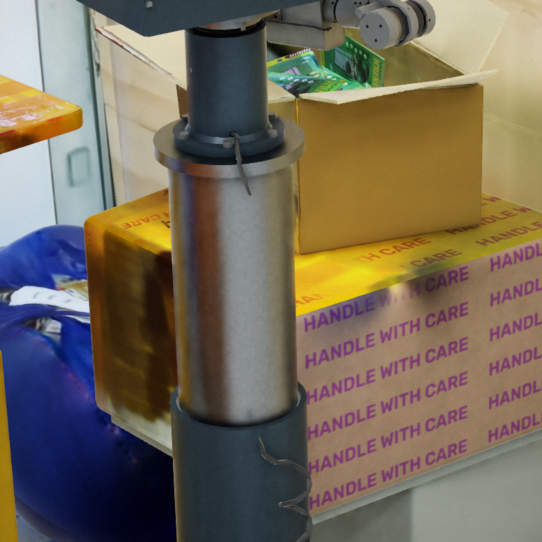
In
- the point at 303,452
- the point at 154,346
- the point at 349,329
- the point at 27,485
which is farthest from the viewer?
the point at 27,485

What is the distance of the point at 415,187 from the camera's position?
276.2cm

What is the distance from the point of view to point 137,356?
287.6cm

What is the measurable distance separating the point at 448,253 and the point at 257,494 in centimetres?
48.3

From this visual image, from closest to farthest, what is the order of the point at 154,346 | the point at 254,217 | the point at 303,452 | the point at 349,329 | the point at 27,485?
the point at 254,217
the point at 303,452
the point at 349,329
the point at 154,346
the point at 27,485

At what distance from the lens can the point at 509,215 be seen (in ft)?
9.340

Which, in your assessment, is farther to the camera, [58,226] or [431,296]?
[58,226]

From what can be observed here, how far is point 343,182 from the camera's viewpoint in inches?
107.25

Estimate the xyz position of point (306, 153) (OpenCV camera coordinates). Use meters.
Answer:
(0.044, -0.145, 2.690)

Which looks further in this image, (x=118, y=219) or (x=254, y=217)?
(x=118, y=219)

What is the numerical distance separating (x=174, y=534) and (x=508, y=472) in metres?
0.839

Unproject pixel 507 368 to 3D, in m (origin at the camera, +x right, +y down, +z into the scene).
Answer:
(0.307, 0.126, 2.828)

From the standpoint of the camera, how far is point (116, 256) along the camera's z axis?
9.332 ft

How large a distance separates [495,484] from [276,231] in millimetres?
781

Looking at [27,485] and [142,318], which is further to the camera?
[27,485]

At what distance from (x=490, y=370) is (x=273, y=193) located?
0.621 meters

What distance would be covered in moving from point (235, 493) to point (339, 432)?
311mm

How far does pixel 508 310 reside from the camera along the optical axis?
2793mm

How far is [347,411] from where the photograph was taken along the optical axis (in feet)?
8.834

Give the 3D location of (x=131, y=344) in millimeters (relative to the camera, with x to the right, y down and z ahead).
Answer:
(-184, 97, 2880)

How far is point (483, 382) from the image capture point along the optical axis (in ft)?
9.223

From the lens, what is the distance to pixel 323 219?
2.735m

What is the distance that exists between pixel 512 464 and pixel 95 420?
2.723 ft
